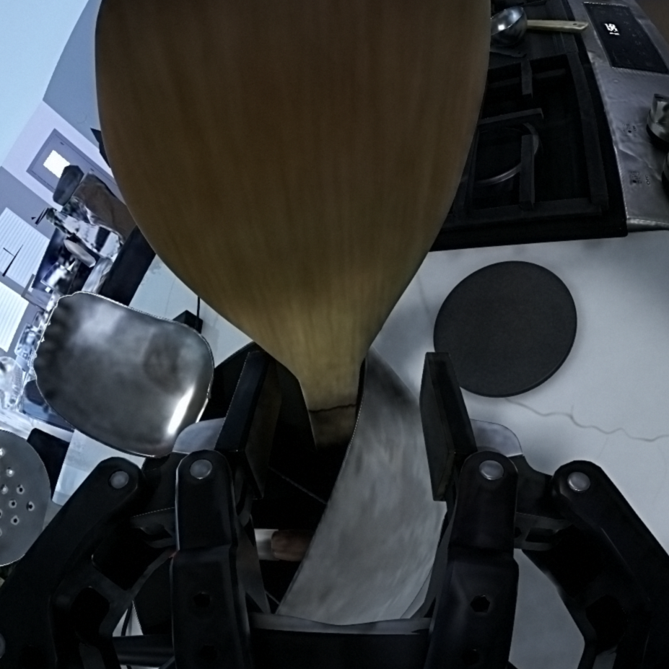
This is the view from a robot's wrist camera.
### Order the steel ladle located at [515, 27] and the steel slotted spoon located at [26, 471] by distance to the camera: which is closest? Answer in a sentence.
The steel slotted spoon is closer to the camera.

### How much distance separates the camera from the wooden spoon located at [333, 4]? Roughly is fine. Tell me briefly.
About 0.04 m from the camera.

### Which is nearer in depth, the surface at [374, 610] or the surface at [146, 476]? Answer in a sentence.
The surface at [146, 476] is closest.

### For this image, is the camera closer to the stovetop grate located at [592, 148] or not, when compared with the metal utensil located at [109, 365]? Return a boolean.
false

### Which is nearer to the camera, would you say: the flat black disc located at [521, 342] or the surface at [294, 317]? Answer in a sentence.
The surface at [294, 317] is closest.

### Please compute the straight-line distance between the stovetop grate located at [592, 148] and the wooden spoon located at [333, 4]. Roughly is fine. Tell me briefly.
0.32 m or so.

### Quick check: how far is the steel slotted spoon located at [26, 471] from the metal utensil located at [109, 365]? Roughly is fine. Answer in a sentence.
My estimate is 0.09 m.

